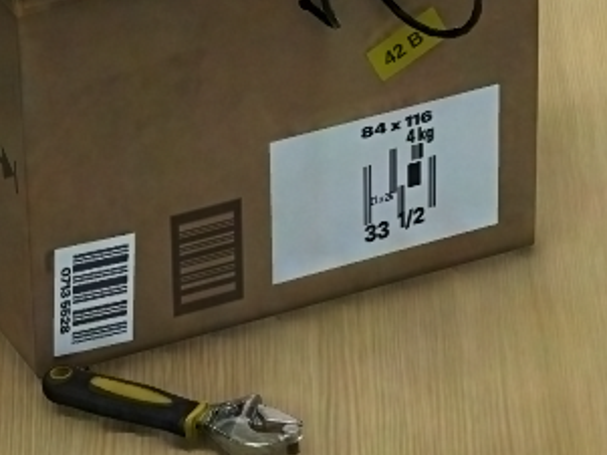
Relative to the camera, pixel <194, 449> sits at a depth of 260 cm.
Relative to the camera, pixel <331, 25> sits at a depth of 257 cm.
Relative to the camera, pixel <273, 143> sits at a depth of 264 cm.
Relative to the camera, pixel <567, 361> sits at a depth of 267 cm.
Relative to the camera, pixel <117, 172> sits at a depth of 261 cm.
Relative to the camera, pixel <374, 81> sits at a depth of 265 cm.
